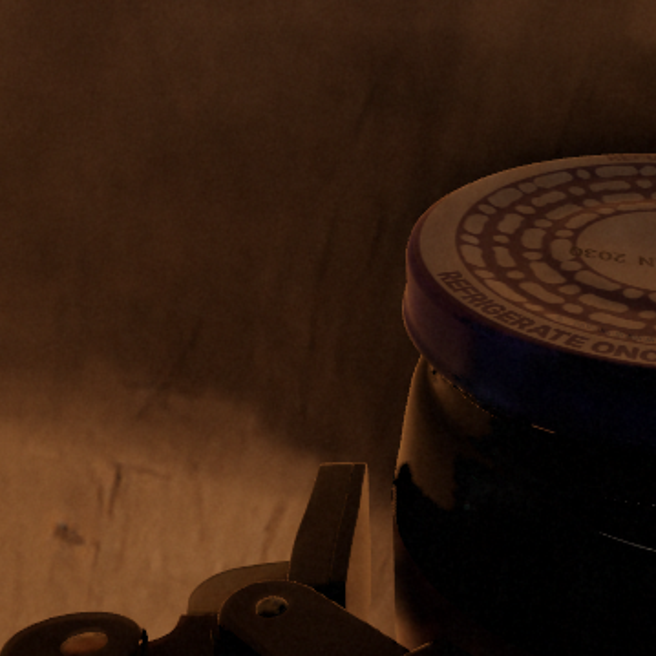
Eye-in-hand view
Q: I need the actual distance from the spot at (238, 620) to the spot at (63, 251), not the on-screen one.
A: 8 cm.
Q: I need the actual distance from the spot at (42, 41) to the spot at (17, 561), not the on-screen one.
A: 10 cm.
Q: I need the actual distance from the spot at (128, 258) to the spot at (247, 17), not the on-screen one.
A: 4 cm.
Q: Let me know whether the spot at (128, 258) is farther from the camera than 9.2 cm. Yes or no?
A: Yes.
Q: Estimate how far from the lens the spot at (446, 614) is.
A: 12 cm.
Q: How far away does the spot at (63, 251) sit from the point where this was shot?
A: 17 cm.
